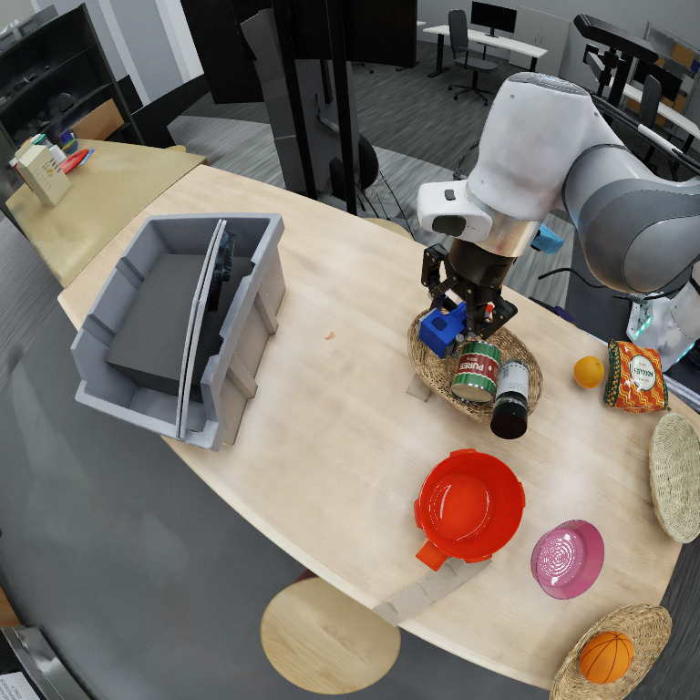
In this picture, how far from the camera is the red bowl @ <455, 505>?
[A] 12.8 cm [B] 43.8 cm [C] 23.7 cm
[B] 43.8 cm
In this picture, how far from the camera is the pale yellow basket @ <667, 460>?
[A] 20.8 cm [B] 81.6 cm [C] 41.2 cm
[C] 41.2 cm
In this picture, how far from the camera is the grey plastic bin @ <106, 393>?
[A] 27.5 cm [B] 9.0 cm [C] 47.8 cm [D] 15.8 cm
[C] 47.8 cm
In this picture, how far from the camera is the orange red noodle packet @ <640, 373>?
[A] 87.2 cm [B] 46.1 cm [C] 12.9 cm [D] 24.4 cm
[B] 46.1 cm
